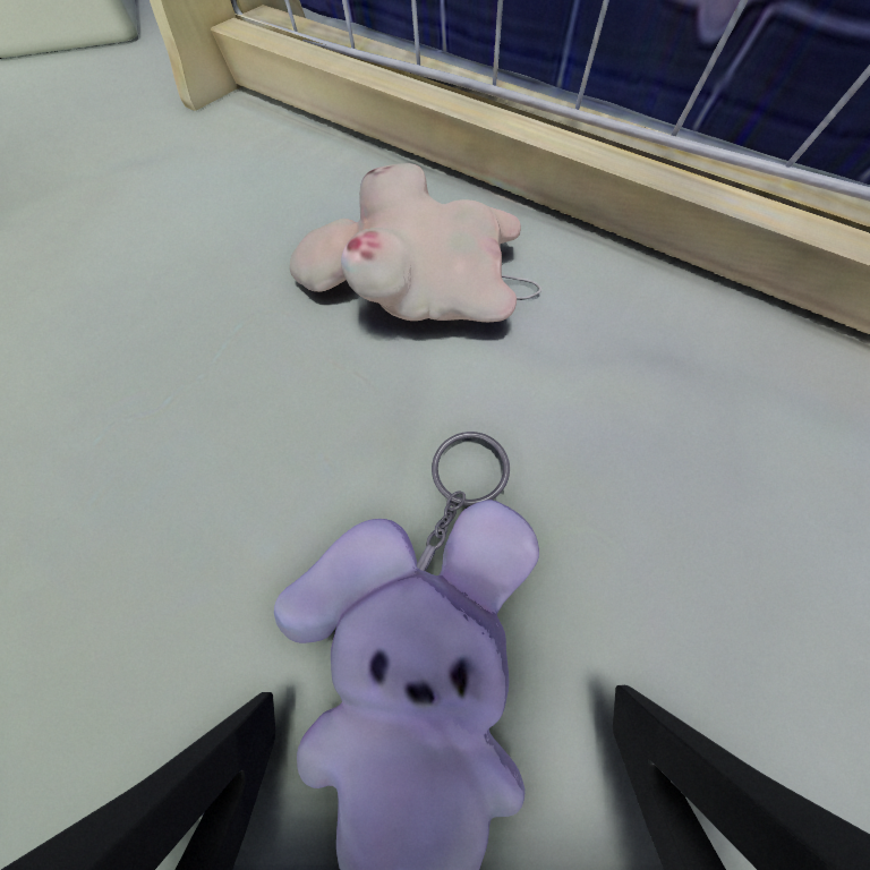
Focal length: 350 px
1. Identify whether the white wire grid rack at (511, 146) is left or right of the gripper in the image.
Right
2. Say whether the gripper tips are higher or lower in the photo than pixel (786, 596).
Lower
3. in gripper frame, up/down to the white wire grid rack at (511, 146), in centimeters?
20.9 cm up
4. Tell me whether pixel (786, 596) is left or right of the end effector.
Right
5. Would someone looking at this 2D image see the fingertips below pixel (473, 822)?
Nope
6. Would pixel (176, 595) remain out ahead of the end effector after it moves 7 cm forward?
Nope
